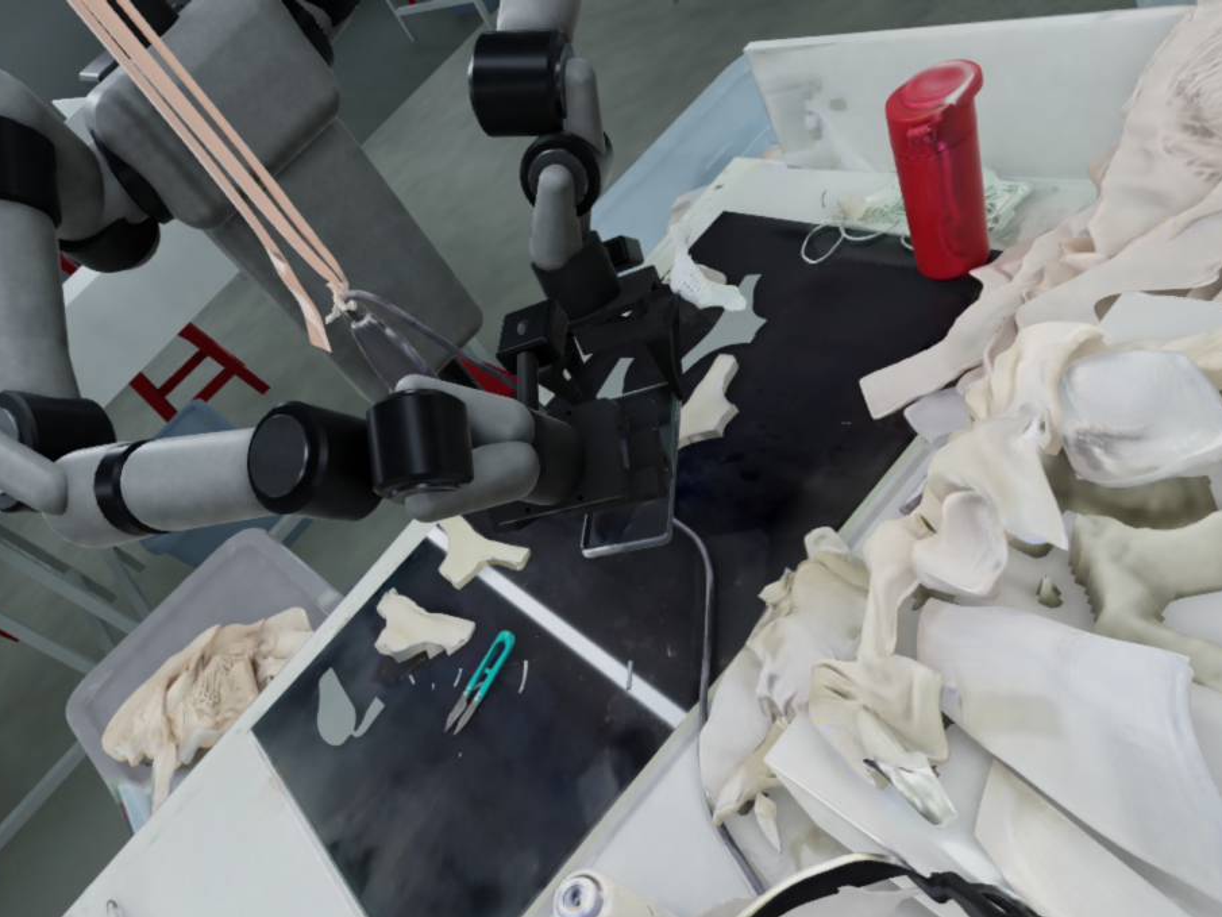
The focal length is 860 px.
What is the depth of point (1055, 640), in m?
0.42
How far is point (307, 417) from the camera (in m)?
0.47
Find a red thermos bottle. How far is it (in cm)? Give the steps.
Location: (944, 230)
Edge pixels: (932, 66), (942, 281)
Size in pixels = sqrt((942 - 932)^2 + (281 - 66)^2) = 215 px
Physical size: about 17.8 cm
Distance = focal length * physical size / size in pixels = 860 * 17.8 / 215 = 71.2 cm
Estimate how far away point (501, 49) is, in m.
0.56
